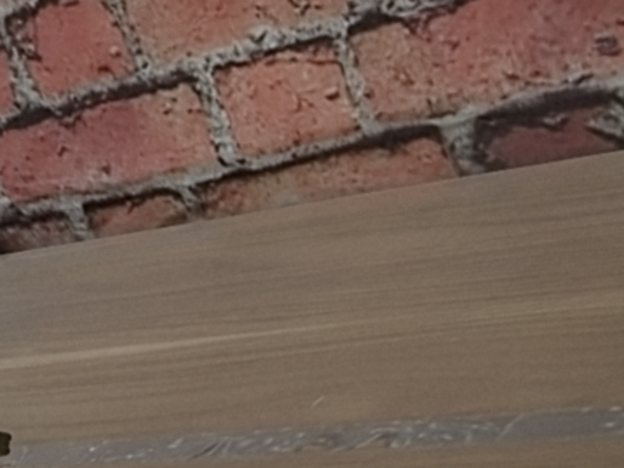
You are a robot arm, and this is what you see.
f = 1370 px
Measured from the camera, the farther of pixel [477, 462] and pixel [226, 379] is pixel [226, 379].
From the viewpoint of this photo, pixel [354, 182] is 811 mm away.
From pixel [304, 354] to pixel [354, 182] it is 214 mm.
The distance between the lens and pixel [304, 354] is 617 mm.
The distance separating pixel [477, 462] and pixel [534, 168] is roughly 293 mm.
